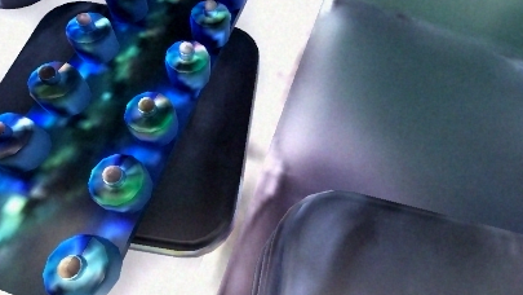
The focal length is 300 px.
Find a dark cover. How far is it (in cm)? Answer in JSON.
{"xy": [202, 192], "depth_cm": 12.1}
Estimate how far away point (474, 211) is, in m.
0.146
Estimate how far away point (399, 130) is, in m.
0.164
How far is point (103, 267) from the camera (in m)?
0.089
